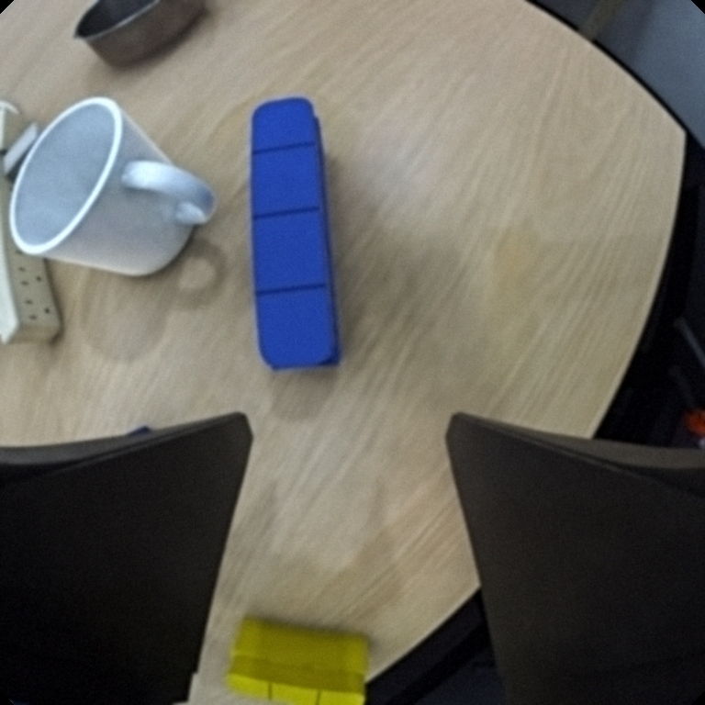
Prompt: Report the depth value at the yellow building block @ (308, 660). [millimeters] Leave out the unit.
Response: 160

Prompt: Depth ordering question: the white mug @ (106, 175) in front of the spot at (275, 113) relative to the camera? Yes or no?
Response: Yes.

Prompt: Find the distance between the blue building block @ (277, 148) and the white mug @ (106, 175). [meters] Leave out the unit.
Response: 0.073

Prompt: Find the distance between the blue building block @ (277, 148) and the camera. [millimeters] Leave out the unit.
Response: 124

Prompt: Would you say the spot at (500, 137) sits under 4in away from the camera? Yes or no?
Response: No.

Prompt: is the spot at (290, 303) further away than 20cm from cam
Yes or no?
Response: No.

